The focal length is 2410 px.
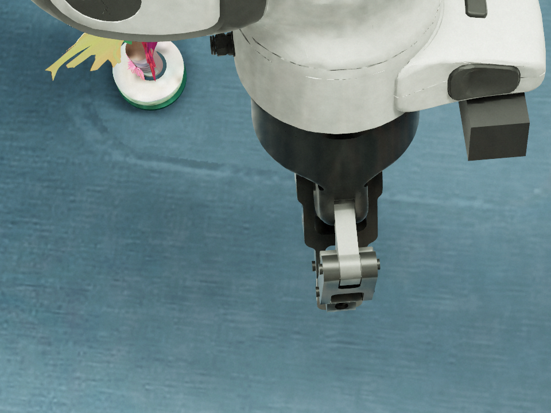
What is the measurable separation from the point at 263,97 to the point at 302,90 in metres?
0.027

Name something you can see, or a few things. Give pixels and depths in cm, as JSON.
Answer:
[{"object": "colorful toy", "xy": [140, 62], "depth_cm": 127.7}]

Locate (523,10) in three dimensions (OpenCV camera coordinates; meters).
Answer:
(0.105, -0.083, 1.019)

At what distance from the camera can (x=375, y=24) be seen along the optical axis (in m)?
0.962

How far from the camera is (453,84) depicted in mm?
1006

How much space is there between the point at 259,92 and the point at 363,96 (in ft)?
0.154

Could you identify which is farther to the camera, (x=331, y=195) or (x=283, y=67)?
(x=331, y=195)

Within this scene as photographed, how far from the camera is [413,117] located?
1051 mm

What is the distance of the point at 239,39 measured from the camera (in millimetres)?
1003

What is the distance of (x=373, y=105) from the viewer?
1001 millimetres

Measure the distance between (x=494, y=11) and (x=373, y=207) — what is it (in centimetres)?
12.9

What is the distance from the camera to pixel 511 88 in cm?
101.6

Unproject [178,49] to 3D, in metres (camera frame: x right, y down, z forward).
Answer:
(-0.053, -0.086, 1.320)

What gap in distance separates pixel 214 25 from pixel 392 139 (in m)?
0.132

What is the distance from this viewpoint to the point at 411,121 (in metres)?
1.050

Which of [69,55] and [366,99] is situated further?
[69,55]

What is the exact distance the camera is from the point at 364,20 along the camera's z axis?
0.957 metres

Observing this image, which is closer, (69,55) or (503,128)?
(503,128)
